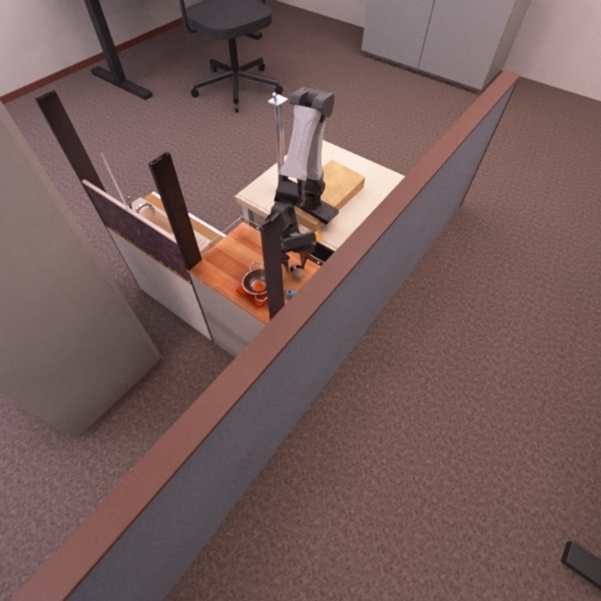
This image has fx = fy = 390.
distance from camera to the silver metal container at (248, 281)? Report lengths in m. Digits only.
1.21

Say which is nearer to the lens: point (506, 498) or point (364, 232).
point (364, 232)

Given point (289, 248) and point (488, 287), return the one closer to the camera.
point (289, 248)

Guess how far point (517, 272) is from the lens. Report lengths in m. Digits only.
1.89

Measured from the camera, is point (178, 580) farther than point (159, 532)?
Yes

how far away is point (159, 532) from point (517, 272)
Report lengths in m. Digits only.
1.82

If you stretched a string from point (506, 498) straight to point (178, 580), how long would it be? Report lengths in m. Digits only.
1.10

